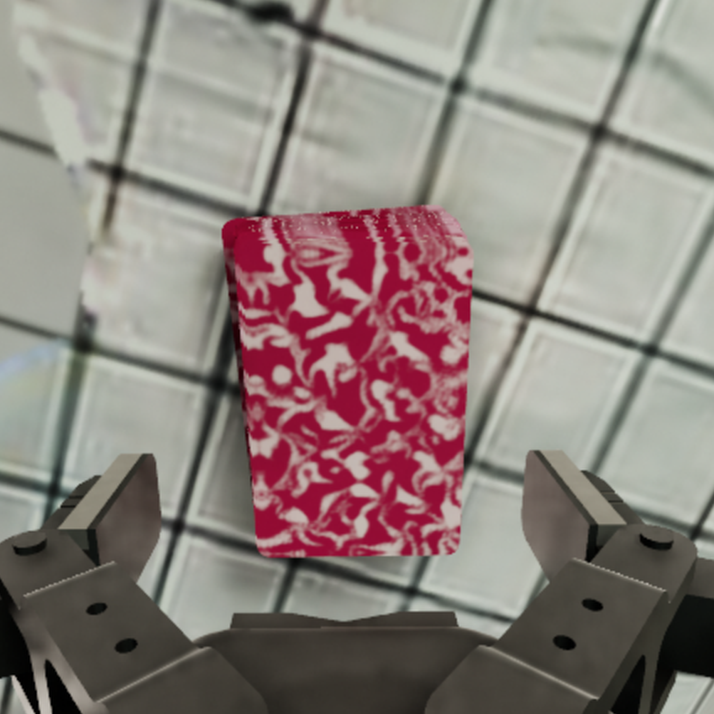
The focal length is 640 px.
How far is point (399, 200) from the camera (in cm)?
16.9
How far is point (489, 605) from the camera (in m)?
0.20
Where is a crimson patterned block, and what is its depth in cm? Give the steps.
Location: (343, 294)
Opposite edges: (352, 215), (365, 555)
Size in the image = sqrt((365 - 352)^2 + (555 - 215)^2) = 340 px
True size: about 9.3 cm
Depth = focal length * true size / size in the image = 640 * 9.3 / 340 = 17.5 cm
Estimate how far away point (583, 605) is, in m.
0.08
